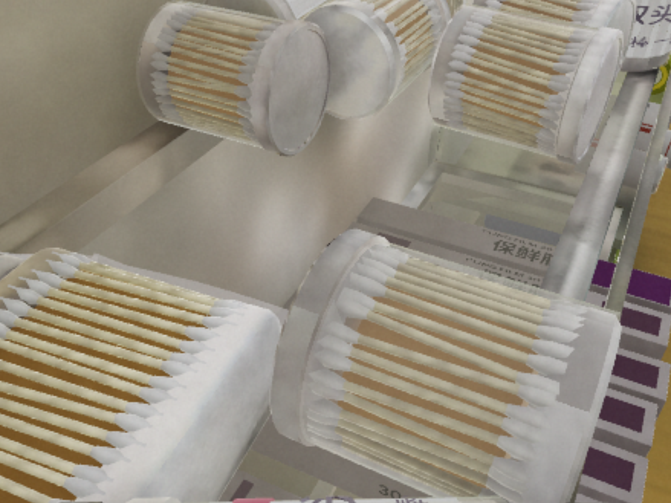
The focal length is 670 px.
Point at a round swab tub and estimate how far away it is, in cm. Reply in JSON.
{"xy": [499, 51], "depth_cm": 28.5}
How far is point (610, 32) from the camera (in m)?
0.28
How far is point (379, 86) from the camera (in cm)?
31.9
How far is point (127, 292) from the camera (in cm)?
18.7
